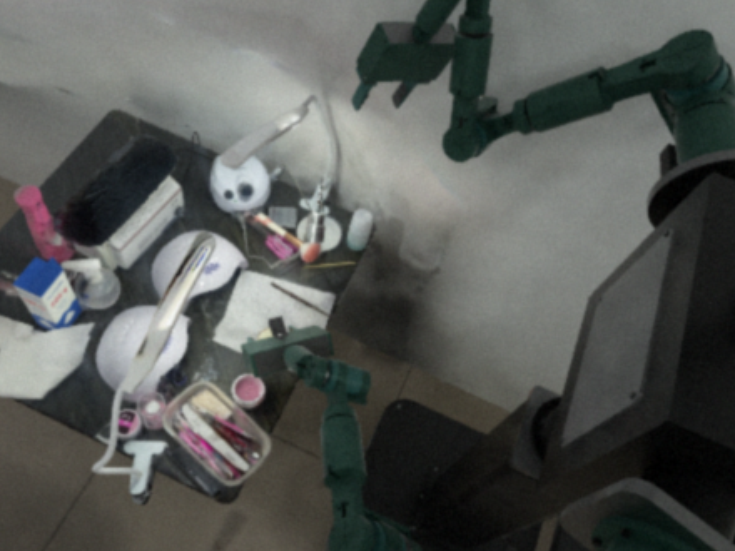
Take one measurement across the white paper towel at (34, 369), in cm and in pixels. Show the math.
True span: about 12.4 cm
Opposite edges: (32, 398), (38, 334)
Apparent span = sqrt((38 - 32)^2 + (398 - 334)^2) = 64 px
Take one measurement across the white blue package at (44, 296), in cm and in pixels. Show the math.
True span: about 9.0 cm
Opposite edges: (28, 307), (68, 282)
Apparent span = sqrt((68 - 28)^2 + (307 - 282)^2) = 47 px
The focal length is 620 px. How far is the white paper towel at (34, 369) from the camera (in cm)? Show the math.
Depth = focal length * true span / apparent span = 620 * 12.4 / 64 = 120.1 cm
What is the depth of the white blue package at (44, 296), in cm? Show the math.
Depth = focal length * true span / apparent span = 620 * 9.0 / 47 = 118.7 cm
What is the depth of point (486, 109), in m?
1.075
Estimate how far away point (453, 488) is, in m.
1.308
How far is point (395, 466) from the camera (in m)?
1.578
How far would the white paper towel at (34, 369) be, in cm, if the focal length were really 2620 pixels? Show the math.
Depth = focal length * true span / apparent span = 2620 * 12.4 / 64 = 507.6 cm
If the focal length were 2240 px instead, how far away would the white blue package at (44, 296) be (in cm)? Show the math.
Depth = focal length * true span / apparent span = 2240 * 9.0 / 47 = 428.9 cm
